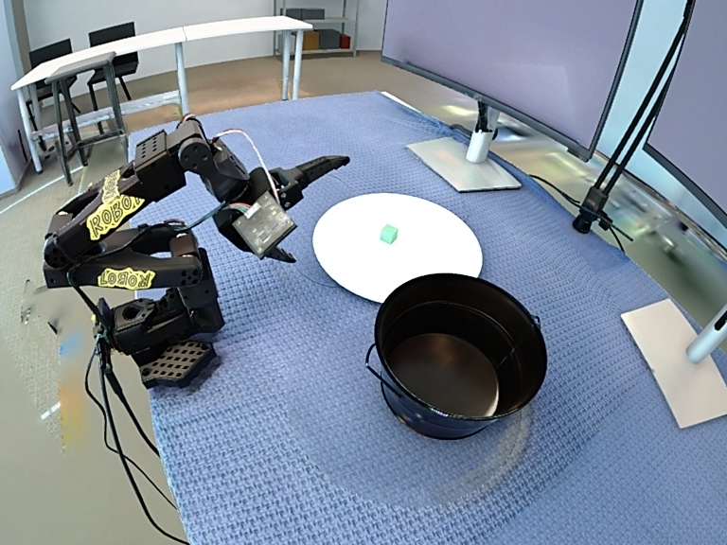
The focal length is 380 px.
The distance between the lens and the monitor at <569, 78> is 46.6 centimetres.
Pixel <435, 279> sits 39.7 centimetres from the camera.
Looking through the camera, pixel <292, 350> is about 41.2 centimetres away.
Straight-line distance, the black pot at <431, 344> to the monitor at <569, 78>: 45.1 centimetres.
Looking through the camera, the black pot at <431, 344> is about 43.0 centimetres away.
